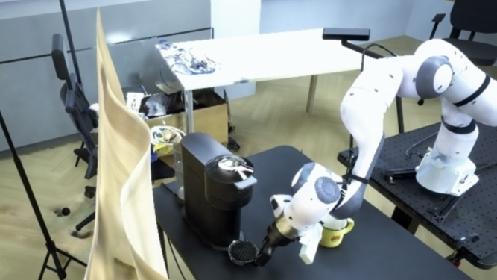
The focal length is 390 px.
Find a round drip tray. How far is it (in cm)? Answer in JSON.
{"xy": [238, 254], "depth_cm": 117.2}
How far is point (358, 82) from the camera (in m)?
1.00
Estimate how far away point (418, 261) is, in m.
1.19
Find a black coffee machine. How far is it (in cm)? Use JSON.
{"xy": [226, 172], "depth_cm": 103.9}
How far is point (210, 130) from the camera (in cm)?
264.4
